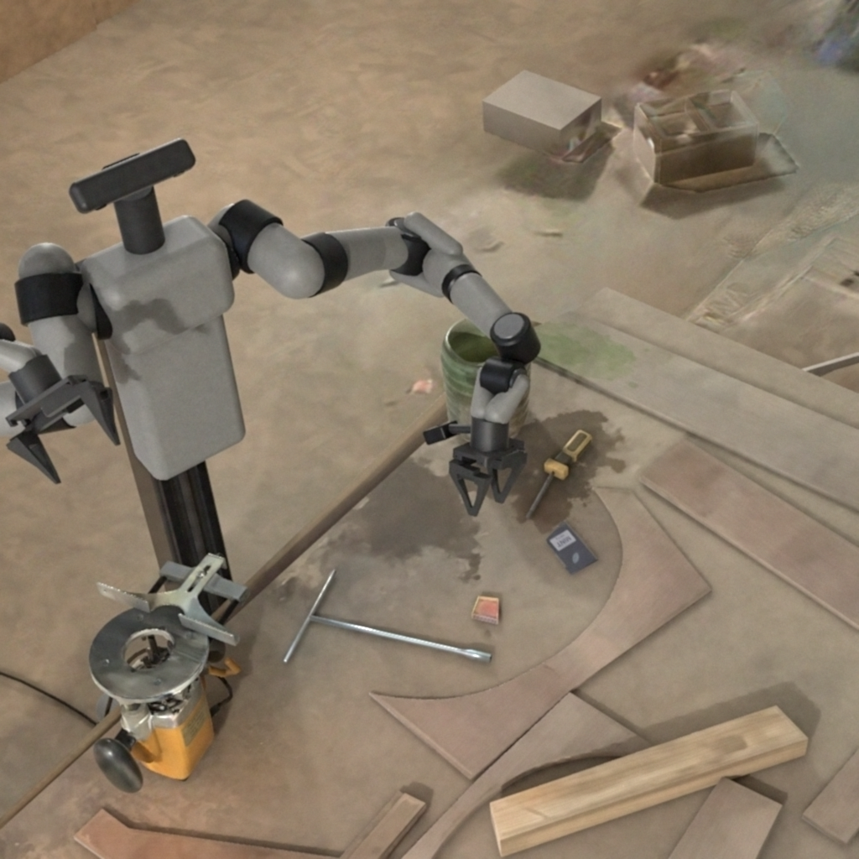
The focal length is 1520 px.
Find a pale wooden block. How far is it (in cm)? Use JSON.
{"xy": [533, 821], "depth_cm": 204.9}
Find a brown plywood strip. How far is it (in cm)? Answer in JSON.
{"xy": [690, 486], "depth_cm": 252.7}
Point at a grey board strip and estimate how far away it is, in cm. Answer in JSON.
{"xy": [664, 373], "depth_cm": 273.9}
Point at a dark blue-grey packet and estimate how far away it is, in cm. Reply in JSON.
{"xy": [575, 562], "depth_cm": 243.6}
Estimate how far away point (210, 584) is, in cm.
212.1
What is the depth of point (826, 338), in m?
3.98
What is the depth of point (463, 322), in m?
2.60
